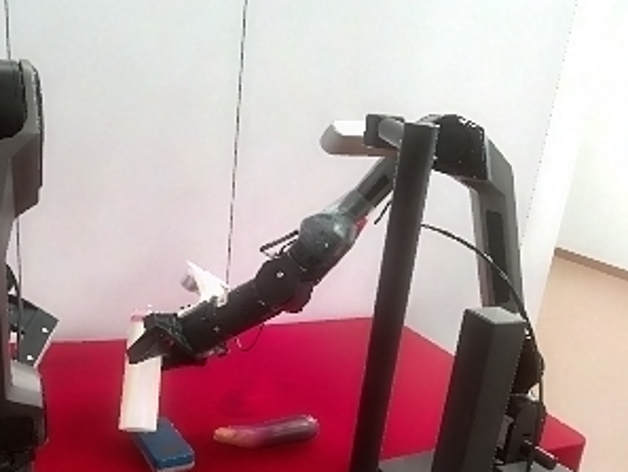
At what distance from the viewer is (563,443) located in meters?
1.053

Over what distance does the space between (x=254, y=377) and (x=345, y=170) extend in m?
0.511

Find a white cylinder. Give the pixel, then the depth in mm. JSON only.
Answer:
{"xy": [134, 398], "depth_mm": 842}

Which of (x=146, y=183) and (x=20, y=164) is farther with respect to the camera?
(x=146, y=183)

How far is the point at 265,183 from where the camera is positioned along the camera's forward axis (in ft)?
4.472

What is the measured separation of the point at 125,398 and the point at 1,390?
360 millimetres

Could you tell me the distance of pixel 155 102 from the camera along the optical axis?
1224 mm

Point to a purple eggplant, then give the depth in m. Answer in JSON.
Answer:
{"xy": [263, 439], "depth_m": 0.904}

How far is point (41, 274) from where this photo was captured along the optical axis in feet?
3.903

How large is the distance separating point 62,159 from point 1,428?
0.721 meters

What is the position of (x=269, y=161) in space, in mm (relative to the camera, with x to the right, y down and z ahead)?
(-92, -142, 1357)

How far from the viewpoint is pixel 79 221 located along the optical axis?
3.946 feet

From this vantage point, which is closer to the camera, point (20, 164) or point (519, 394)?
point (20, 164)

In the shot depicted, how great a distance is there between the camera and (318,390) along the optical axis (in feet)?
3.727

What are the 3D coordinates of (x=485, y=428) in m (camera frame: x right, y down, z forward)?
(0.152, 0.172, 0.582)

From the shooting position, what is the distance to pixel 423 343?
4.676ft

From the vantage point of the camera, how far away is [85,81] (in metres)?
1.160

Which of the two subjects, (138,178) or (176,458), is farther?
(138,178)

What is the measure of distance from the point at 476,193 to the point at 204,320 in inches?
14.33
